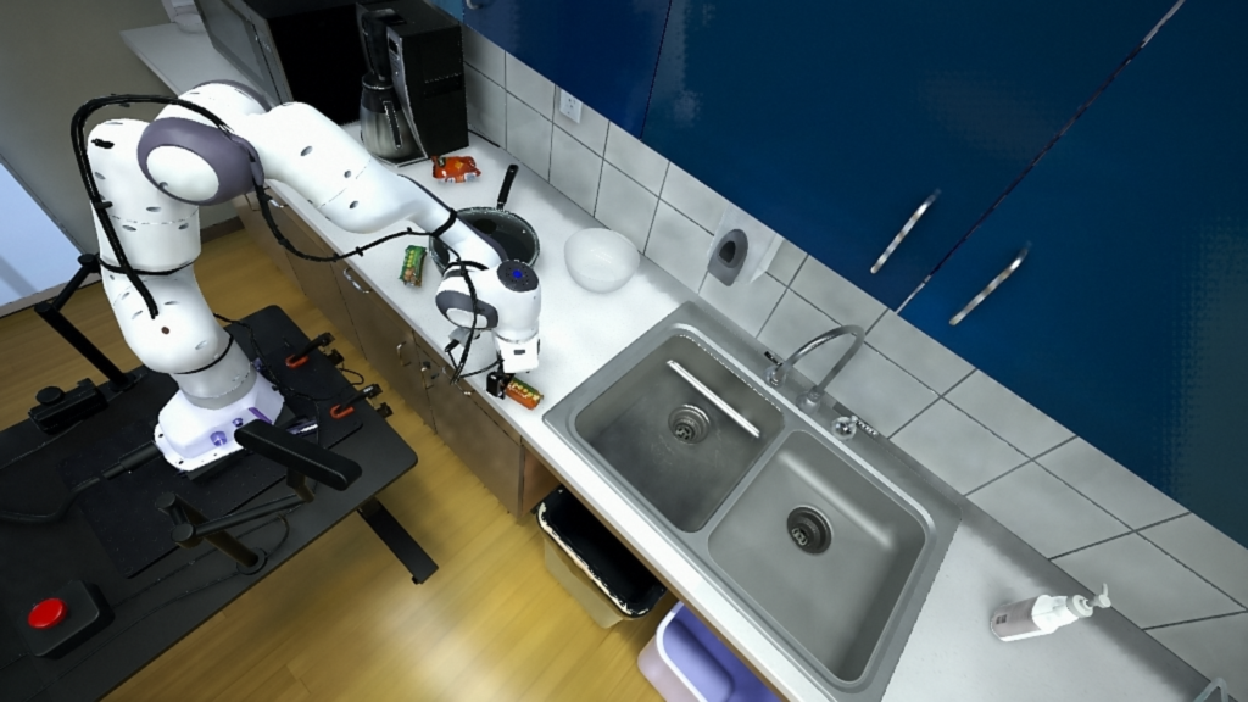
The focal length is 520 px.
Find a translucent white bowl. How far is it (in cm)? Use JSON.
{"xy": [605, 267], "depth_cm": 144.4}
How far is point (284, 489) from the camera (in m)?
1.06
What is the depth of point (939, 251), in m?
0.60
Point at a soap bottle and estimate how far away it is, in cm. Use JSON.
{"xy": [1036, 619], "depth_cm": 94.4}
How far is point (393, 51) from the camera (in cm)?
133.8
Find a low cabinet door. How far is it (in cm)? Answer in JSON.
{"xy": [333, 307], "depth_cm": 188.3}
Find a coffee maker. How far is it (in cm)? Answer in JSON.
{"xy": [407, 54], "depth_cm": 132.6}
